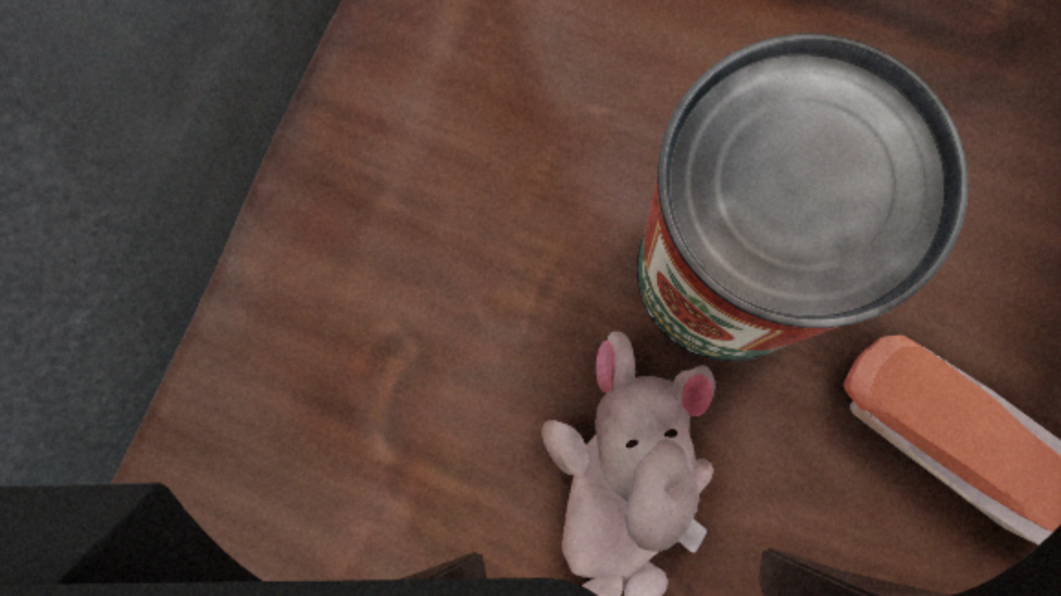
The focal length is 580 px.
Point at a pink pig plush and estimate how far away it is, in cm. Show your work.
Location: (617, 505)
Edge pixels: (561, 470), (712, 473)
Apparent size = sqrt((712 - 561)^2 + (473 - 470)^2) = 151 px
Physical size ≈ 4.8 cm
Distance = focal length * physical size / apparent size = 580 * 4.8 / 151 = 18.4 cm
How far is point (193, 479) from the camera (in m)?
0.198
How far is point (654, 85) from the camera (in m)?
0.208
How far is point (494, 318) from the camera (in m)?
0.201
